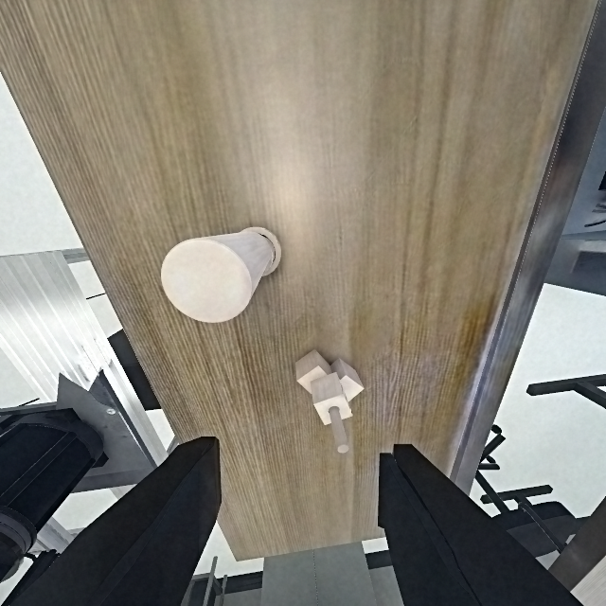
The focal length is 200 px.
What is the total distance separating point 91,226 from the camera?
16.2 cm

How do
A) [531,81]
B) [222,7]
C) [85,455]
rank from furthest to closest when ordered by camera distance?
1. [85,455]
2. [531,81]
3. [222,7]

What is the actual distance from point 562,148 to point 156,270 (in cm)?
36.7

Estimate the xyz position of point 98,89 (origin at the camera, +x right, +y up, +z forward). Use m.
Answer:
(-0.139, 0.145, 0.134)

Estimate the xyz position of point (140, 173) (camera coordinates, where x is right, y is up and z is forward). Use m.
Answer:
(-0.126, 0.100, 0.152)

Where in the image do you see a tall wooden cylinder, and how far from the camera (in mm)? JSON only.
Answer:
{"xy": [208, 289], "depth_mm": 67}

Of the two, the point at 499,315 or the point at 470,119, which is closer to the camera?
the point at 470,119

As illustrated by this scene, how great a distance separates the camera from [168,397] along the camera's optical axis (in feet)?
0.756

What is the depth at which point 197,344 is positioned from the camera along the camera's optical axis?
20.9 cm

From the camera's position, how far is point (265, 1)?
0.125 meters

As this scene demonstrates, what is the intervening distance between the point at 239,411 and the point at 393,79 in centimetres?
34.9

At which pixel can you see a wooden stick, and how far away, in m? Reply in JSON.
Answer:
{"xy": [335, 412], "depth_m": 0.172}

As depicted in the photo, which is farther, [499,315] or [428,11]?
[499,315]

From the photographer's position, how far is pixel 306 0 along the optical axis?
0.126 metres

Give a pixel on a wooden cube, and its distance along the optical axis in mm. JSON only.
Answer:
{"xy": [312, 365], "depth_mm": 201}

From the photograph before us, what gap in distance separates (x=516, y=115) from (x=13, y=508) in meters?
0.512

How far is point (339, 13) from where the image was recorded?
0.130 metres

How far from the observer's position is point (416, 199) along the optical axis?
174 millimetres

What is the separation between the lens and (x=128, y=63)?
5.13 inches

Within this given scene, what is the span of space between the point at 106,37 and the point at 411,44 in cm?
20.2
